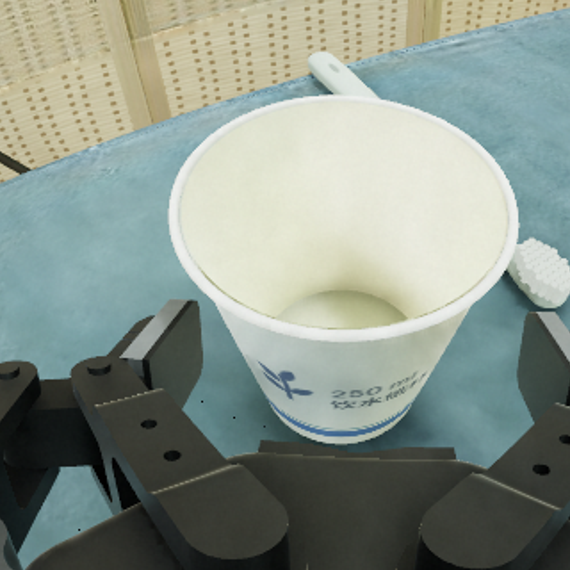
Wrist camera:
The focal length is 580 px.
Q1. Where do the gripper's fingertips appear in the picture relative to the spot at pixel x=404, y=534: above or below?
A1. above

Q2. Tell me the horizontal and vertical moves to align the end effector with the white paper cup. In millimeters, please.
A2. right by 2, then up by 26

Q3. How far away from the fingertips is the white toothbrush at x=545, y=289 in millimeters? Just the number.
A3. 82

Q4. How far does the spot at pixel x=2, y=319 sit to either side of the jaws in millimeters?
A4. left by 140

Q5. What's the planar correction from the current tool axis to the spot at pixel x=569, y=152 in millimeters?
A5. right by 98, then up by 35

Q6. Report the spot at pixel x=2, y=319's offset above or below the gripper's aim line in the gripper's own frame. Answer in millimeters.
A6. down by 20

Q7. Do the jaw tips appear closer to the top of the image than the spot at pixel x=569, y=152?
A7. no

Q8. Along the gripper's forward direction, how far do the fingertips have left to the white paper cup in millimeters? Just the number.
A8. 27

